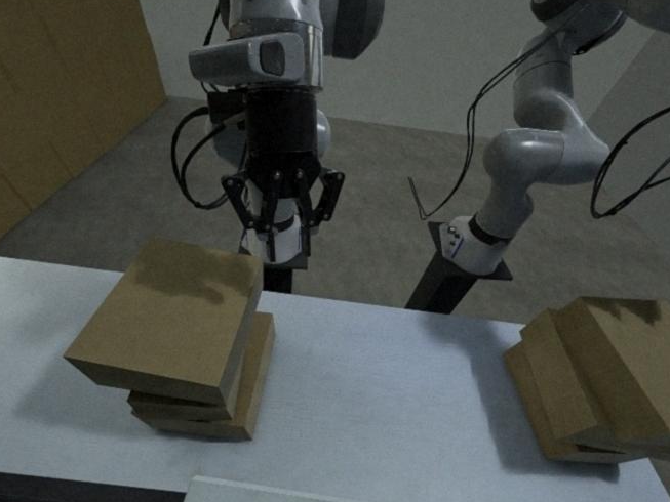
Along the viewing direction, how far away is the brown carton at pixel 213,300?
42.4 centimeters

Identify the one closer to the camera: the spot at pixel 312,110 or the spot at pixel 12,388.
the spot at pixel 312,110

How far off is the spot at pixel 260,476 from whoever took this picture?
49.6 centimeters

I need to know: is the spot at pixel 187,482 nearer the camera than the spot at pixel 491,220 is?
yes

